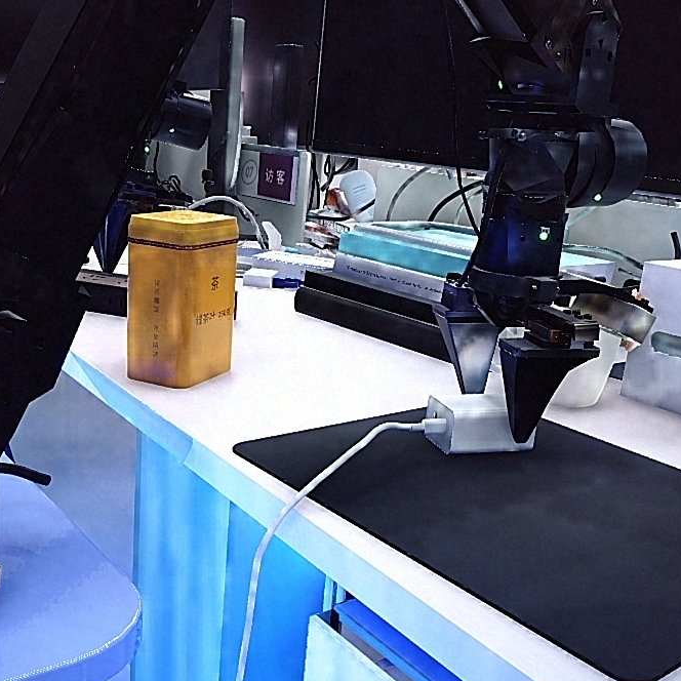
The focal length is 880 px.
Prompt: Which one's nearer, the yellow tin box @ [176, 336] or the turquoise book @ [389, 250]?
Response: the yellow tin box

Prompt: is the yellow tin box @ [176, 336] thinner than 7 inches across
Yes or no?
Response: yes

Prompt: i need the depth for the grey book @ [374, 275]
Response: ~38.1 inches

